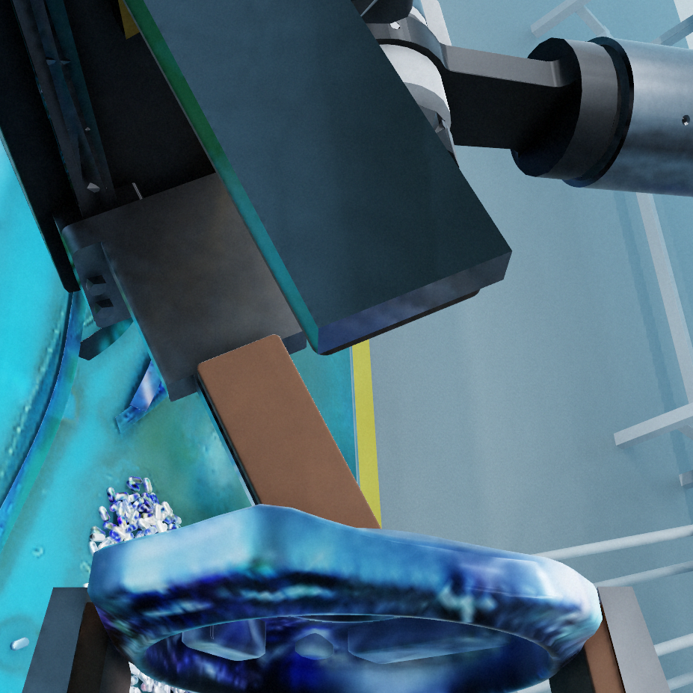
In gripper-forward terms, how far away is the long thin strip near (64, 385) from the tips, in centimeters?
Around 28.2 centimeters
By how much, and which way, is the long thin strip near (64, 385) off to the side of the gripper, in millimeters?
Left 118 millimeters
